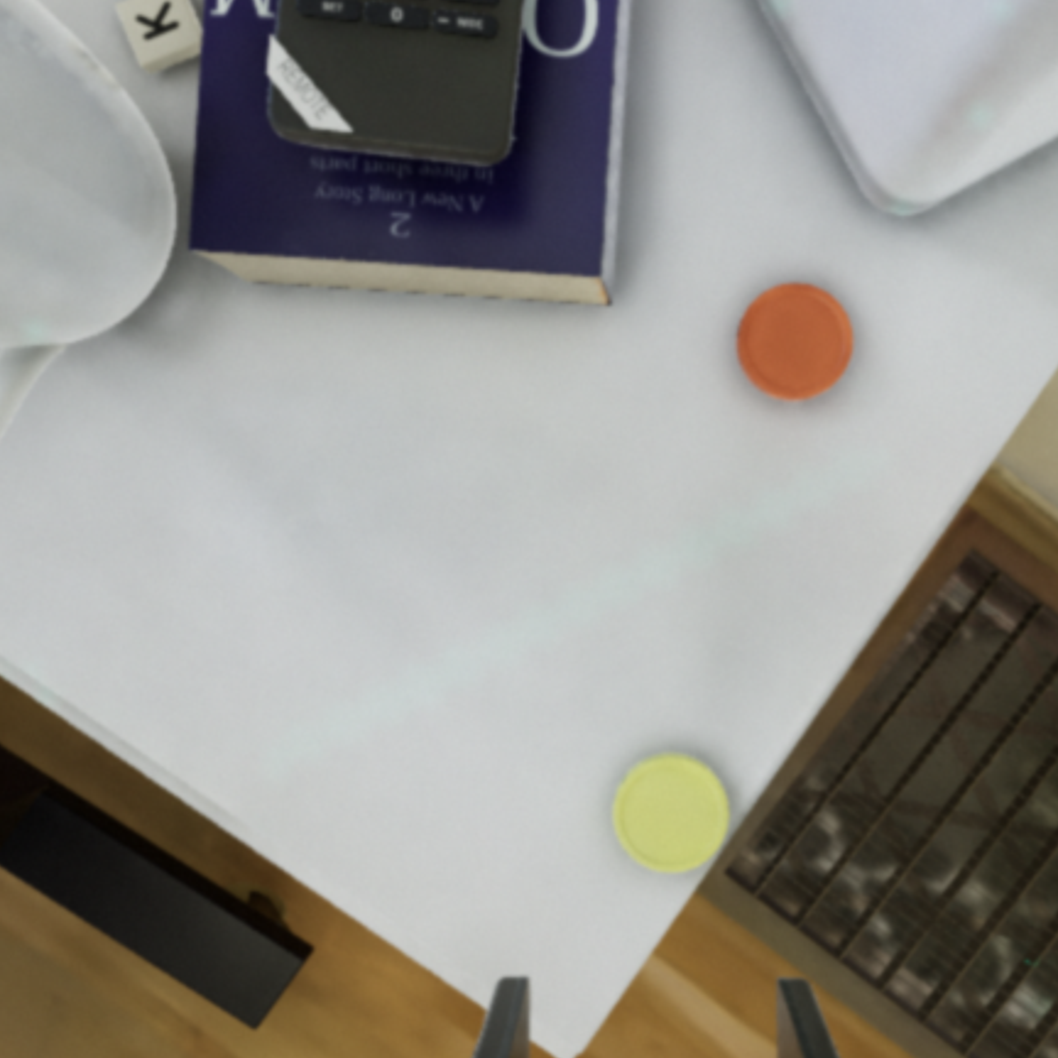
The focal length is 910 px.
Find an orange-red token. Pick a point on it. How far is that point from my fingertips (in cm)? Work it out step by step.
Where the fingertips would meet: at (653, 1022), depth ≈ 18.0 cm
Orange-red token: at (806, 361), depth ≈ 25.6 cm
Ahead = object depth - fingertip depth = 25.6 - 18.0 = 7.6 cm
Right of the fingertips ≈ 4.5 cm
Down from the fingertips ≈ -14.6 cm
Straight-line distance = √(ahead² + right² + down²) = √(7.6² + 4.5² + (-14.6)²) = 17.1 cm
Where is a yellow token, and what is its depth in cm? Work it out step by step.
Position in the image: (674, 787)
Opposite edges: (671, 751), (671, 871)
Apparent span = 871 - 751 = 120 px
Physical span ≈ 3.4 cm
Distance = focal length × physical span / apparent span = 910 × 3.4 / 120 = 25.8 cm
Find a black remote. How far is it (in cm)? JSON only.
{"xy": [417, 6], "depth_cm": 20.6}
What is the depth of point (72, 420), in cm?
26.0
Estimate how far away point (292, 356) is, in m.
0.26
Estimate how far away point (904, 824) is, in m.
0.92
